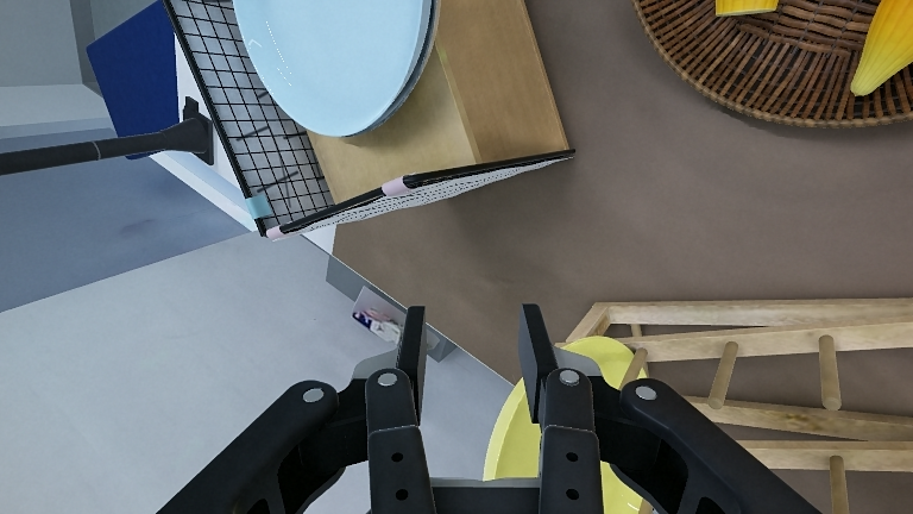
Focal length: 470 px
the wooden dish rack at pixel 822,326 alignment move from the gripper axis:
0.24 m right, then 0.08 m down.
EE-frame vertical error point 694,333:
0.11 m down.
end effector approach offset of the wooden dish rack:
0.13 m.
